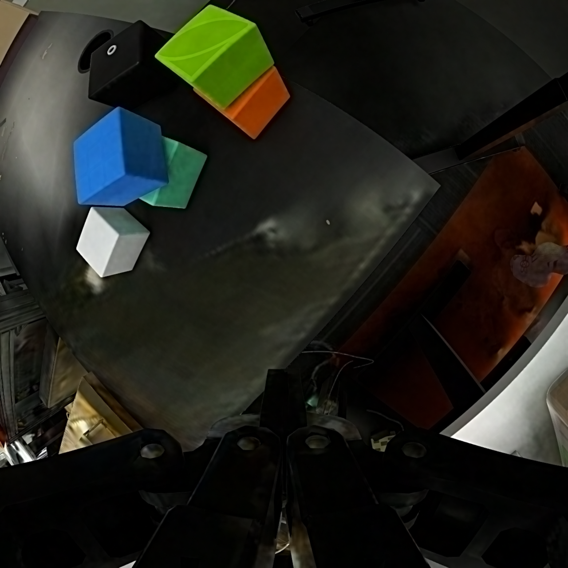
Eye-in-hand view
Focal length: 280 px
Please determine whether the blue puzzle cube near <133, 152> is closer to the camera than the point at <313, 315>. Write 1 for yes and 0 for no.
1
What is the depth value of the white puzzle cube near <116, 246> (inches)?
9.3
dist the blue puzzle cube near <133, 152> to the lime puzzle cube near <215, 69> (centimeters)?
8.1
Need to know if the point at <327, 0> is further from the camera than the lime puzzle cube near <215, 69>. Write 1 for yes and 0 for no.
1
